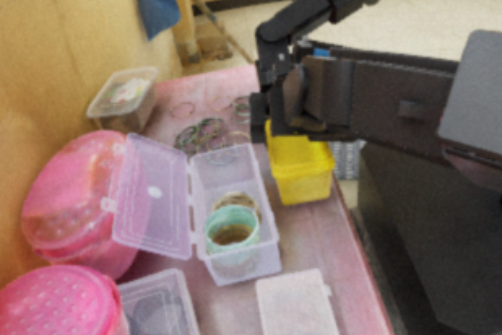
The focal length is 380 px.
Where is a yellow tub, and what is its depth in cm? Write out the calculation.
Location: (311, 192)
Opposite edges: (279, 192), (331, 184)
Span in the image = √((331 - 279)² + (192 - 184)²) = 53 px
Physical span ≈ 7.5 cm
Depth = focal length · physical span / span in the image = 380 · 7.5 / 53 = 53.8 cm
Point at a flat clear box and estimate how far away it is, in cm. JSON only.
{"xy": [298, 314], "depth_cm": 39.0}
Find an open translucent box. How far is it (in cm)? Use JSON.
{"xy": [148, 171], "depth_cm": 48.2}
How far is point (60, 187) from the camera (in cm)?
45.2
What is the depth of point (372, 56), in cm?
29.4
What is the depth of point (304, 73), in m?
0.38
